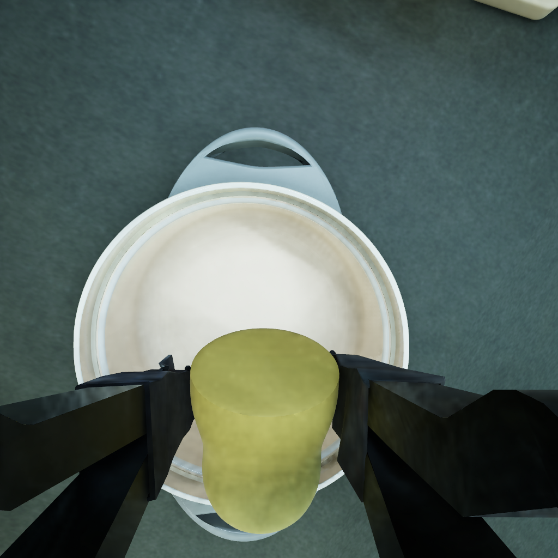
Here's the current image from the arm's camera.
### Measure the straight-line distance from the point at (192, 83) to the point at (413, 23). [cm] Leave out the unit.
10.3

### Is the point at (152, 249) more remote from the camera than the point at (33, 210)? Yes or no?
No

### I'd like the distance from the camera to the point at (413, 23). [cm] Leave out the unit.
17.6

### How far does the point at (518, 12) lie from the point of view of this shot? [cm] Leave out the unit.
17.4

